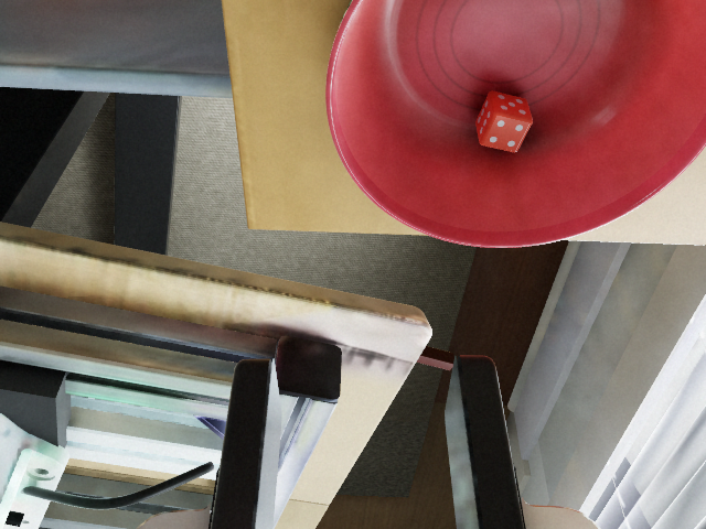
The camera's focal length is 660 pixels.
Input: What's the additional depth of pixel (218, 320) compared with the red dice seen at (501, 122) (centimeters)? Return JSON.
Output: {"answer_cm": 16.8}
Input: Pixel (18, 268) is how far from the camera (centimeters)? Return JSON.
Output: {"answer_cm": 37.4}
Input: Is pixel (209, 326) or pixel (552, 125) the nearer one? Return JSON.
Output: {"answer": "pixel (552, 125)"}
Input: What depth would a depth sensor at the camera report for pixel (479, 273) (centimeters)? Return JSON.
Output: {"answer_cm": 139.6}
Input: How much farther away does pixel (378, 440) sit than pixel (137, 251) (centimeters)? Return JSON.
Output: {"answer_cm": 147.7}
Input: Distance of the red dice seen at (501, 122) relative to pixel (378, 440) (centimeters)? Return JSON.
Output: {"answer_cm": 172.2}
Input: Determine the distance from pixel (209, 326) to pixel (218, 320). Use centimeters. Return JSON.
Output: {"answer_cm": 0.7}
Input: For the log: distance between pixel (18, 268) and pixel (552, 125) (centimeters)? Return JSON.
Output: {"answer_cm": 29.6}
